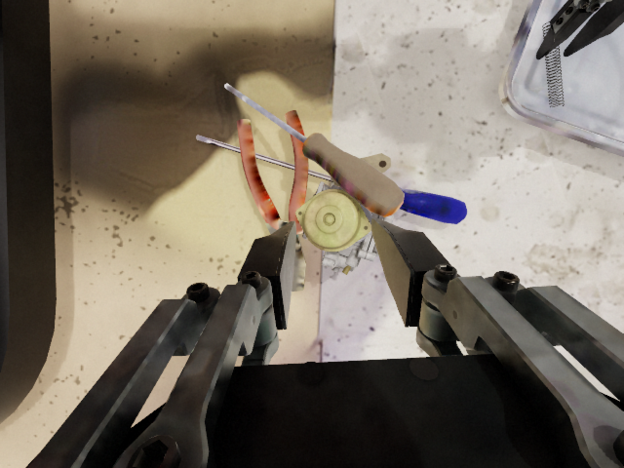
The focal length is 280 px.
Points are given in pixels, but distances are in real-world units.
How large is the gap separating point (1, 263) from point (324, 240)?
259 millimetres

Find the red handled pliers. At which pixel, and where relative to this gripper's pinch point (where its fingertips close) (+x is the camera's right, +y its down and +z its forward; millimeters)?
(270, 211), offset (-54, -19, 153)

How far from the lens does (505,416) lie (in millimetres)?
39

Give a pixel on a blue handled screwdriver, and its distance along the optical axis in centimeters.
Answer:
(450, 210), 27.4 centimeters

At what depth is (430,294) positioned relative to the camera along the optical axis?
72 mm

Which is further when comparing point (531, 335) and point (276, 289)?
point (276, 289)

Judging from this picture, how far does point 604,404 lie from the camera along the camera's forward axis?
0.04 m

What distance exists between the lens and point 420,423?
0.130 ft

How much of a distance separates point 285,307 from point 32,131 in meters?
0.31

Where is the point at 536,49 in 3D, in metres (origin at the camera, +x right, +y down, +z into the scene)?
(0.239, -0.197, 0.298)

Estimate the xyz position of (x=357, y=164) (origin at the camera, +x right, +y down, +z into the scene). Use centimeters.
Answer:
(3.5, -5.4, 21.5)

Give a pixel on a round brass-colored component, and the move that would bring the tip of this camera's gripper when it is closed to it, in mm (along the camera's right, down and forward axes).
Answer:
(345, 227), offset (16, -1, 82)

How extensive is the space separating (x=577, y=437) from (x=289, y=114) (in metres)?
0.29

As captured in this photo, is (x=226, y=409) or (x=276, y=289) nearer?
(x=226, y=409)

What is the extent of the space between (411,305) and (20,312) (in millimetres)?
315

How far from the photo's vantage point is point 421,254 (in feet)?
0.29

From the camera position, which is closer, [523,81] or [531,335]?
[531,335]

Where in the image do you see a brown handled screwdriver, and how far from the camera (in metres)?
(358, 187), 0.212 metres

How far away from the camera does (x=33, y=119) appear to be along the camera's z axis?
0.25 meters

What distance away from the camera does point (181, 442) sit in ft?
0.11

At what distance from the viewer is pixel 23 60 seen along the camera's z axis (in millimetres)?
241
